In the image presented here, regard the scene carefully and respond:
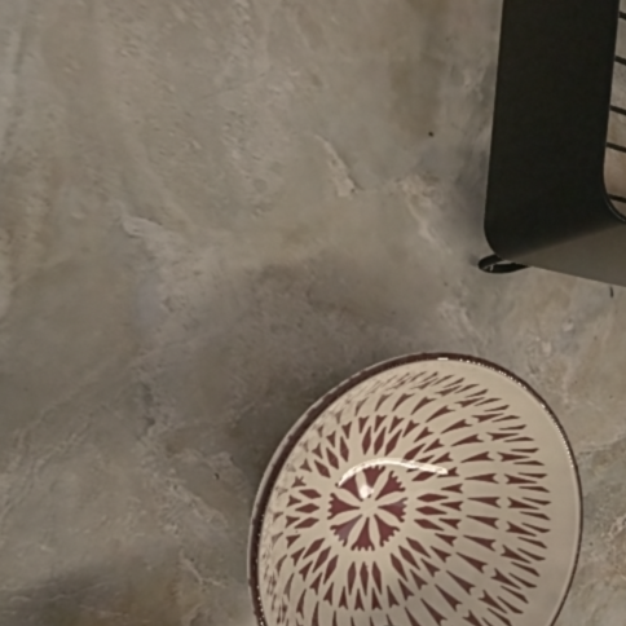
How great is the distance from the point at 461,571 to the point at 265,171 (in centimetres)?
16.8

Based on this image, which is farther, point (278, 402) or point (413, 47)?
point (413, 47)

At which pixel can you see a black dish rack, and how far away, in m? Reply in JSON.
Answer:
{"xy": [554, 186], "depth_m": 0.166}

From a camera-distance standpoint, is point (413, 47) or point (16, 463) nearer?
point (16, 463)

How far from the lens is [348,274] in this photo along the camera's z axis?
203 mm

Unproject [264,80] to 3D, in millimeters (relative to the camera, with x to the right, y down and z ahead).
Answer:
(-18, -79, 203)

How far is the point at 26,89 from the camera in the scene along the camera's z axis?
0.575ft

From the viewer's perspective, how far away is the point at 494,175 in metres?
0.197

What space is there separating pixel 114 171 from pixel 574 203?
0.148 meters

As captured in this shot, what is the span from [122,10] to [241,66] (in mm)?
41

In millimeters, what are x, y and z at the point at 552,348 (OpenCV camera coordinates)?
(111, 21, 232)

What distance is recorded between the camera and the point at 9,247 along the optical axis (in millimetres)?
165

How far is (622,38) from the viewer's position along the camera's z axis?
10.43 inches

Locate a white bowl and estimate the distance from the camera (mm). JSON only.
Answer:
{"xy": [454, 445], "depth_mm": 182}

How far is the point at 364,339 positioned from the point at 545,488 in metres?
0.087

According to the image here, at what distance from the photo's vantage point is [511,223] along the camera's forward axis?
0.184m

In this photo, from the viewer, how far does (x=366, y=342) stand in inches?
7.93

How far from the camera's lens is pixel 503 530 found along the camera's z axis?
172 mm
